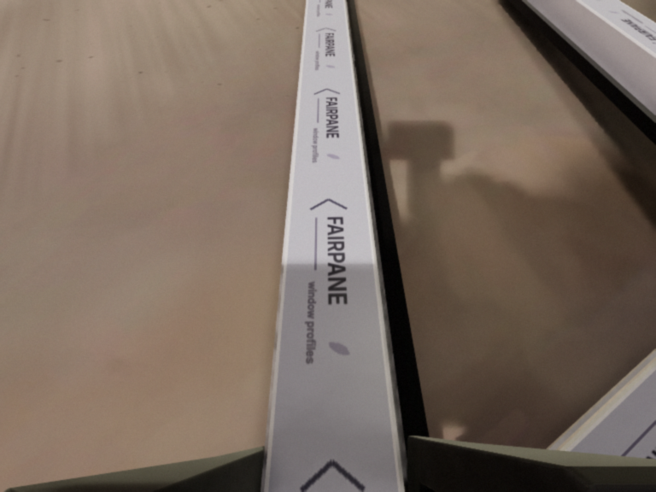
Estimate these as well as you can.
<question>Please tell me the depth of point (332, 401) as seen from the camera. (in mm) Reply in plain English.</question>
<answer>From the lens, point (332, 401) is about 105 millimetres away.</answer>
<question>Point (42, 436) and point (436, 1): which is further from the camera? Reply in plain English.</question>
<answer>Of the pair point (42, 436) and point (436, 1), the one farther out is point (436, 1).</answer>
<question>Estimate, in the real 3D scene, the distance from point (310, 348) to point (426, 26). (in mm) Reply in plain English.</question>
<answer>As the crow flies, point (310, 348) to point (426, 26) is 415 millimetres.</answer>
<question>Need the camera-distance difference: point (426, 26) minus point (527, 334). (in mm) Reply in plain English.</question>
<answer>Measured from the camera, point (426, 26) sits behind point (527, 334) by 228 millimetres.</answer>
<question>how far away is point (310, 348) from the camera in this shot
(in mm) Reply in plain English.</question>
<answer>The distance between the lens and point (310, 348) is 115 millimetres.</answer>
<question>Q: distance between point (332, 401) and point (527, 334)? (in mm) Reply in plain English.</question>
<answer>The direct distance between point (332, 401) and point (527, 334) works out to 126 millimetres.</answer>
